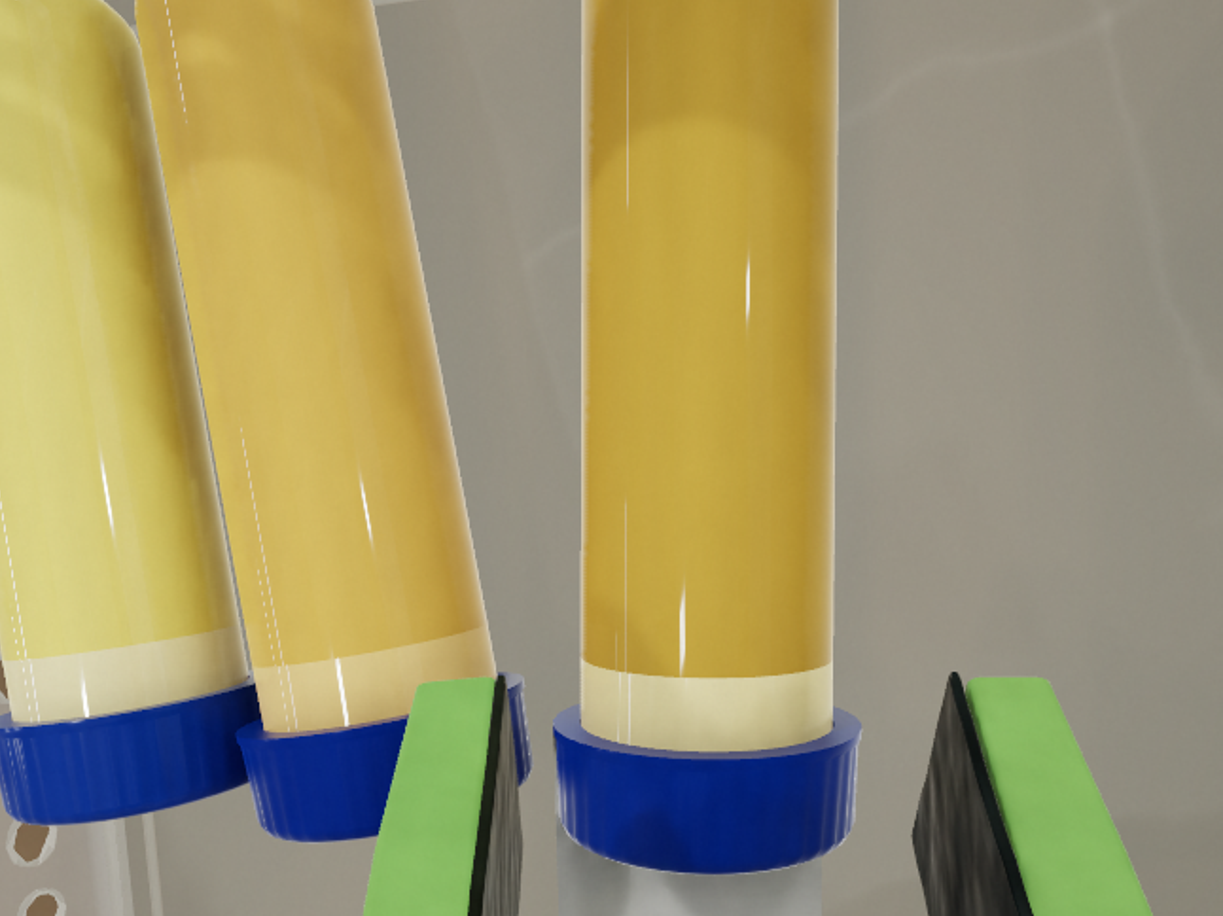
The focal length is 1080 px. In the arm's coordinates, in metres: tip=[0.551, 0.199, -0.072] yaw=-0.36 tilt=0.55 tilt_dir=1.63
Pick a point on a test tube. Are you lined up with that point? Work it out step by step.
Test tube: pixel (248, 0)
Where the gripper would land: (739, 723)
Error right in the picture ≈ -0.053 m
Error up in the picture ≈ 0.074 m
Picture right, in the arm's axes = (cos(yaw), sin(yaw)) = (cos(-0.36), sin(-0.36)) = (0.936, -0.352)
Picture up, in the arm's axes = (-sin(yaw), cos(yaw)) = (0.352, 0.936)
Move = error right × picture right + error up × picture up = -0.053 × (0.936, -0.352) + 0.074 × (0.352, 0.936) = (-0.024, 0.088) m
Goal = tip + move = (0.551, 0.199) + (-0.024, 0.088) = (0.527, 0.287) m
Distance to move = √((-0.024)² + 0.088²) = 0.091 m
Lined up (within 0.02 m)? 0.091 ≥ 0.02, so no
